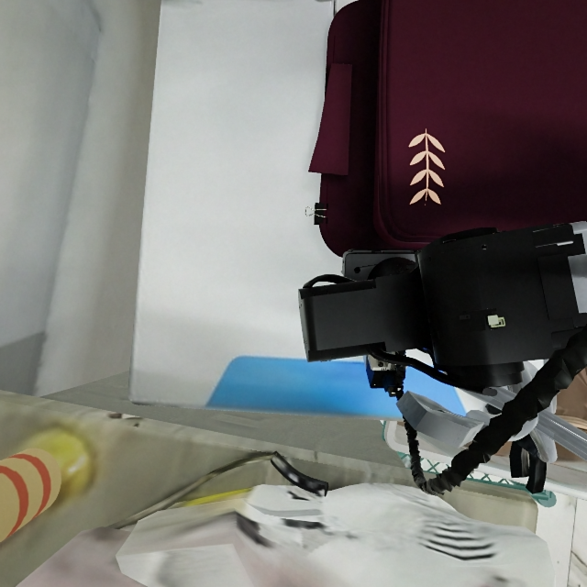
[INFO] depth margin the point at (337, 246) over the point at (436, 378): 22.9 cm
[INFO] viewer distance to the point at (360, 304): 25.3 cm
[INFO] camera range to the point at (363, 352): 27.9 cm
[INFO] the point at (532, 205) vs the point at (310, 355) closest: the point at (310, 355)
[INFO] camera range to the point at (350, 289): 27.8 cm
[INFO] estimated 3D distance, the point at (363, 352) to the point at (337, 246): 21.4 cm
[INFO] 3D distance between the point at (532, 205) and the point at (436, 378): 28.5 cm
